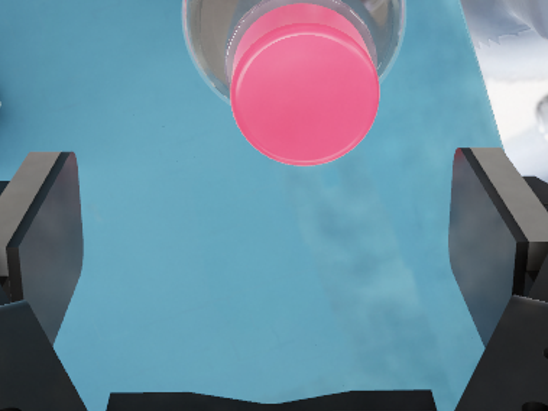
<question>Estimate the straight-line distance from the gripper tips to pixel <363, 55>.
A: 2.9 inches
B: 1.8 inches</question>
<answer>B</answer>
